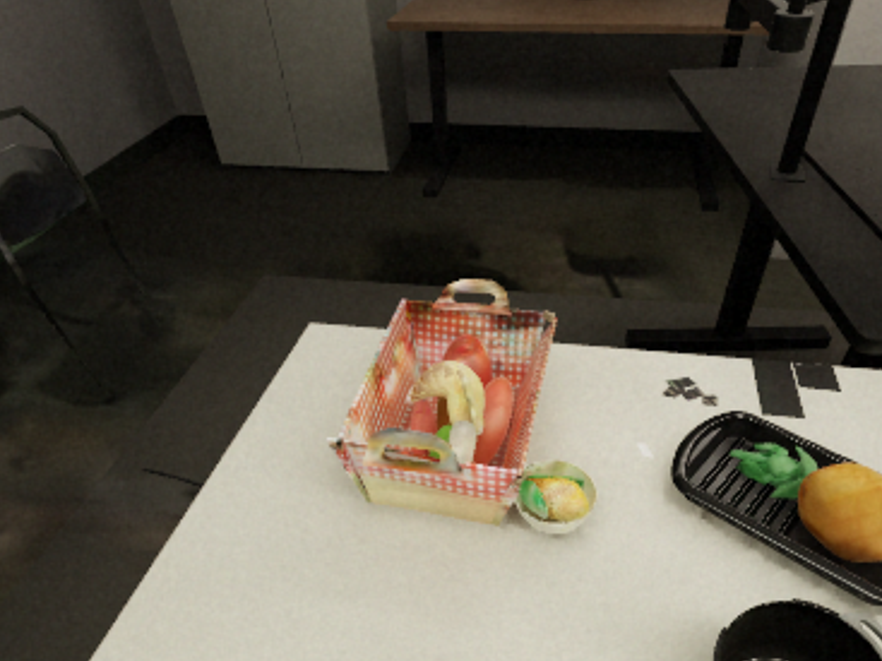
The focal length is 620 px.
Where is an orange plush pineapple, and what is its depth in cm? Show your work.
Pixel: (861, 513)
Opposite edges: (829, 550), (868, 466)
Size in pixels = √((868 − 829)² + (550 − 466)²) = 93 px
Physical size ≈ 8.4 cm
Depth = focal length × physical size ÷ size in pixels = 620 × 8.4 ÷ 93 = 56.0 cm
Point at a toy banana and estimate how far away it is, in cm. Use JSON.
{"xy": [462, 419], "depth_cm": 59.1}
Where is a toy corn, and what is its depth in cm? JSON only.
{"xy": [556, 491], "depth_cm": 58.7}
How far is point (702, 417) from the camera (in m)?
0.733
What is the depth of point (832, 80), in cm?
155.5
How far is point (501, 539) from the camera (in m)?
0.613
